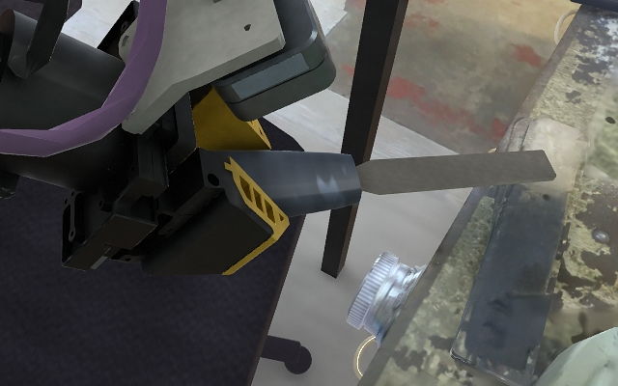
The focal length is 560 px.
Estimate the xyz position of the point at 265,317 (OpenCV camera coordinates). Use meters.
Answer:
(-0.057, 0.160, 0.727)

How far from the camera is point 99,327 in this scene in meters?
0.707

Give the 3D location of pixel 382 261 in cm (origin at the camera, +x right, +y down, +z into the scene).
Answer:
(5.3, 4.9, 40.5)

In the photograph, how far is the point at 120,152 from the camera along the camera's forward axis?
212 millimetres

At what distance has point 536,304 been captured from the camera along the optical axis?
0.308 m

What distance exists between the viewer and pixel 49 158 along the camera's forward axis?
7.96 inches

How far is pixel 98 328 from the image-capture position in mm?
706

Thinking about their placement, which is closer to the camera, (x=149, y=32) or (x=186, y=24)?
(x=149, y=32)

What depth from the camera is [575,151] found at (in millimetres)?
372

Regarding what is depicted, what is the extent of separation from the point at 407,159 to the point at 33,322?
58.8 cm

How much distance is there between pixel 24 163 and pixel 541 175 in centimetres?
26.4

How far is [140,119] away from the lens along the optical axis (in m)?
0.199

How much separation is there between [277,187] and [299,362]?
0.949 meters

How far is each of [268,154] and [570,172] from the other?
201 mm

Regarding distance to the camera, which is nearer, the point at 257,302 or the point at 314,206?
the point at 314,206

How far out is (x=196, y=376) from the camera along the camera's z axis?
26.77 inches

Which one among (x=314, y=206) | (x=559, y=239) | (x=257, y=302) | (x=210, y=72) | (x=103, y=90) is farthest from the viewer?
(x=257, y=302)

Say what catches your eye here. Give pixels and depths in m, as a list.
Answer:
- metal file (317, 190): 0.285 m
